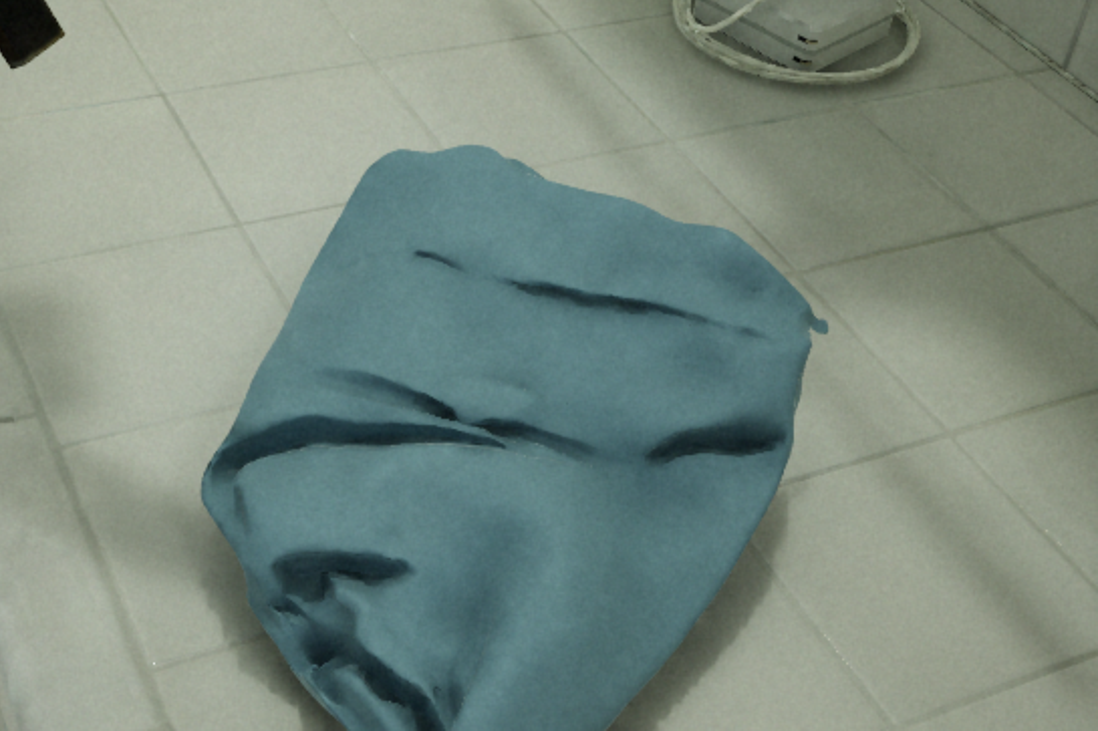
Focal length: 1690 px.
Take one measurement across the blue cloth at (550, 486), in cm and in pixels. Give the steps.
Real span ≈ 18.3 cm
Endpoints: (272, 342), (726, 578)
Span in the image = √((726 - 272)² + (578 - 342)²) = 512 px
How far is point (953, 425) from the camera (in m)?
0.69
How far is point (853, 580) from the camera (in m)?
0.62
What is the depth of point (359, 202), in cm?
67.0
